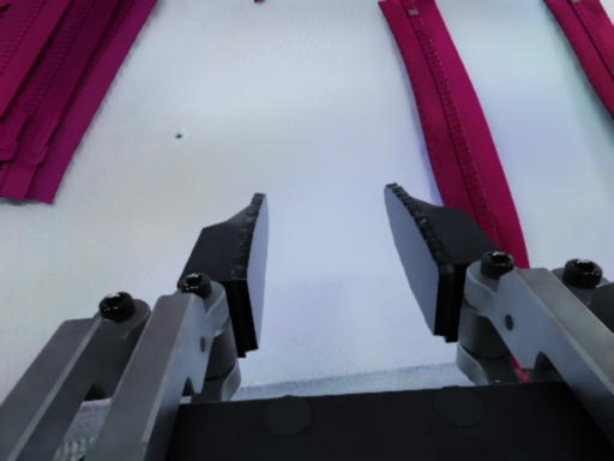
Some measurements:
Figure out the distance from the fingertips to the spot at pixel column 505, row 196. Roughly is fine. Answer in a sentence. Answer: From the end effector fingertips to the spot at pixel column 505, row 196 it is 3 inches.
how far is the spot at pixel column 19, row 43 off the gripper line vertically in the hand cam
Roughly is fine. Answer in a sentence. Answer: On the wrist cam picture, the spot at pixel column 19, row 43 is away from where the fingers aim, vertically, by 2 inches up.
Does the spot at pixel column 19, row 43 lie on the left-hand or right-hand side of the gripper? Answer in a sentence. Answer: To center on the spot at pixel column 19, row 43, the arm must translate left.
I want to know the distance between the gripper fingertips and the spot at pixel column 23, row 11. Roughly is fine. Answer in a sentence. Answer: The spot at pixel column 23, row 11 sits 8 inches from the gripper's fingertips.
What is the depth value of the spot at pixel column 19, row 43? Roughly is fine. Answer in a sentence. Answer: The camera is separated from the spot at pixel column 19, row 43 by 8 inches.
